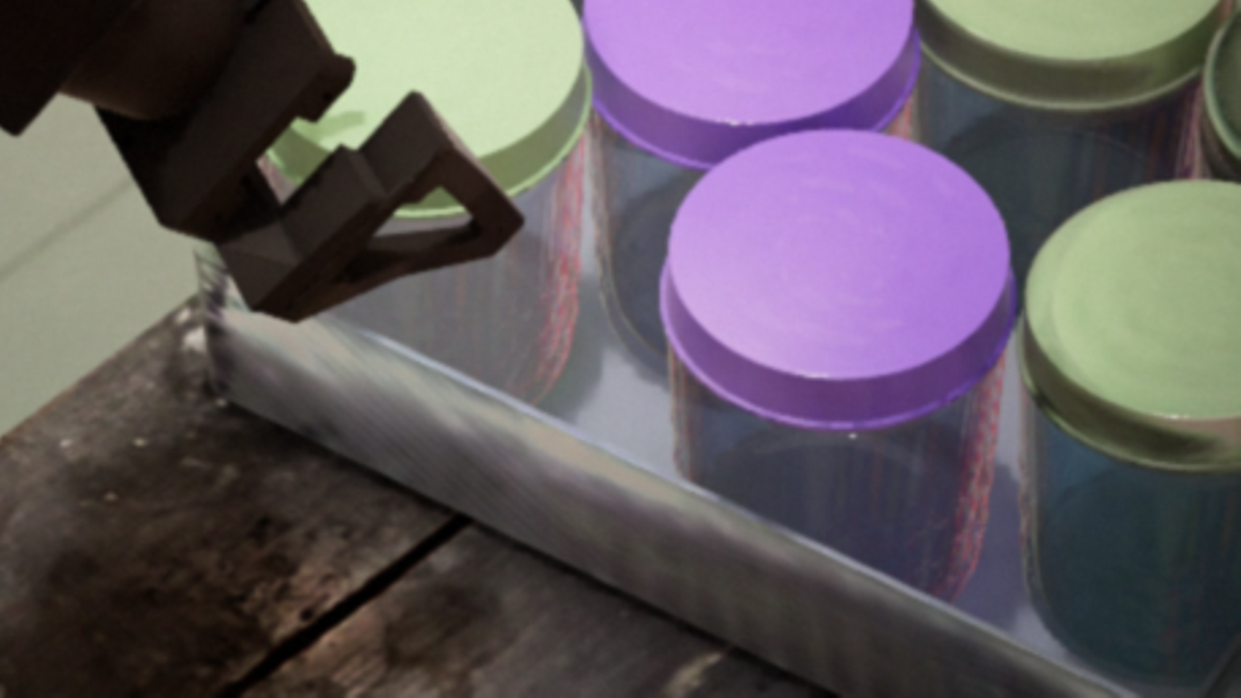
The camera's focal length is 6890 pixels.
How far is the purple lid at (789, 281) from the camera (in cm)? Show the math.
Real span: about 9.6 cm
Opposite edges: (659, 281), (1015, 281)
Apparent span = 1015 - 659 = 356 px
Distance from the camera = focal length * real span / apparent span = 6890 * 9.6 / 356 = 185.8 cm
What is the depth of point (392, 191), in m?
1.734
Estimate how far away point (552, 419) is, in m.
1.917
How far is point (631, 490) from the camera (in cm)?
191.4
